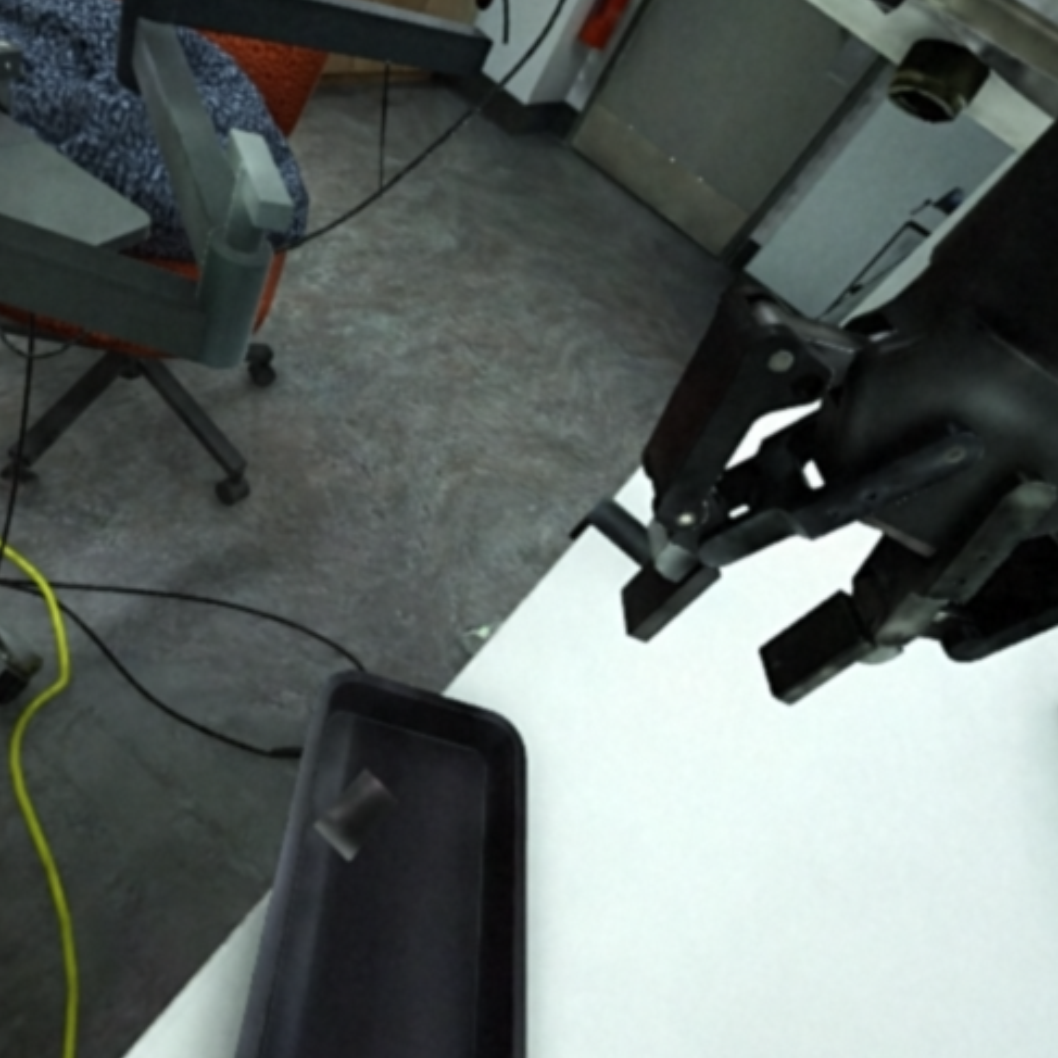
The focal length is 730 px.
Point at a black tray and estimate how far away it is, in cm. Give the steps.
Location: (374, 1019)
Edge pixels: (245, 1006), (527, 1010)
Apparent size = √((527 − 245)² + (1010 − 1006)²) = 282 px
Real size ≈ 12.1 cm
Depth = focal length × real size / apparent size = 730 × 12.1 / 282 = 31.3 cm
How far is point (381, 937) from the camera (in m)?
0.335
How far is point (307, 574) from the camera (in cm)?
141.3
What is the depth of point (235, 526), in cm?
141.4
